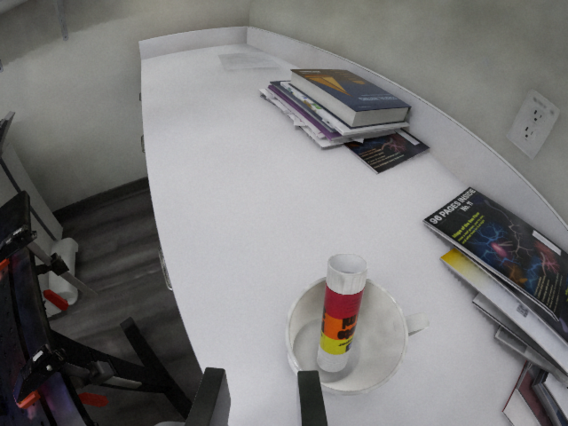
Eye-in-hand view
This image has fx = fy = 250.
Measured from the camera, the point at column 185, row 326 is 23.2 centimeters away.
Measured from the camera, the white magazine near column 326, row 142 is 46.5 centimeters away.
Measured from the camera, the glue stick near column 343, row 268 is 18.5 centimeters away.
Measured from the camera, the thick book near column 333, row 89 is 48.2 centimeters away.
